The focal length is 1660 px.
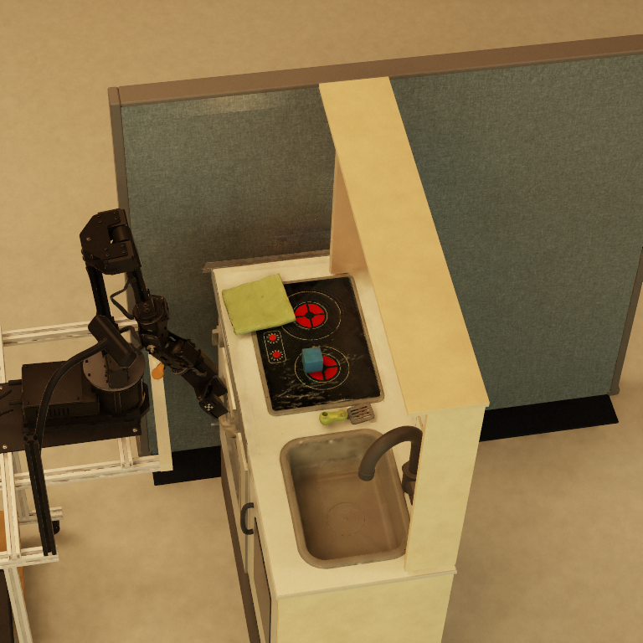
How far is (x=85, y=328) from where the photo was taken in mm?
2863

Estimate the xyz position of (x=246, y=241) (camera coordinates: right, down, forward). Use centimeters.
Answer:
(-13.8, -14.8, 306.9)

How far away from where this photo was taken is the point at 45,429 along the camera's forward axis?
8.807 feet

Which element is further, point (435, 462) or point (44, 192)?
point (44, 192)

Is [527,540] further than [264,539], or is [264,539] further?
[527,540]

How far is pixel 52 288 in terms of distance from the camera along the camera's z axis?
375.0 centimetres

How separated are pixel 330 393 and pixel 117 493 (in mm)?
833

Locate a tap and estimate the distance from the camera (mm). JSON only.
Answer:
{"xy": [408, 487], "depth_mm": 2590}

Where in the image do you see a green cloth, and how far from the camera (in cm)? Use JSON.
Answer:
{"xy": [240, 306], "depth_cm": 283.7}

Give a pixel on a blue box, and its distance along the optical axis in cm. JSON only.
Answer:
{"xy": [316, 357], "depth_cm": 274.5}

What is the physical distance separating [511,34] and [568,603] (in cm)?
168.9

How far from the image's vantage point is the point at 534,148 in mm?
3036

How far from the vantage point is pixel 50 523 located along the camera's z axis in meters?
2.51

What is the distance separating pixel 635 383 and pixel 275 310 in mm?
1123

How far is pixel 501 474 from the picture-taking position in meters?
3.47

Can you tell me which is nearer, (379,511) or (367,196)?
(367,196)

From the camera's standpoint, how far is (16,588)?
2631mm

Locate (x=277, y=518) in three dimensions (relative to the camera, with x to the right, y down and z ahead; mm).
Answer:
(-68, 307, 2585)

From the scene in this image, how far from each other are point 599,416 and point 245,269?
1.03 metres

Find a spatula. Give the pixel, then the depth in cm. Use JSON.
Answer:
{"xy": [328, 417], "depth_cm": 268.5}

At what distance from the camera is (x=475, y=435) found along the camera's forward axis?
89.71 inches
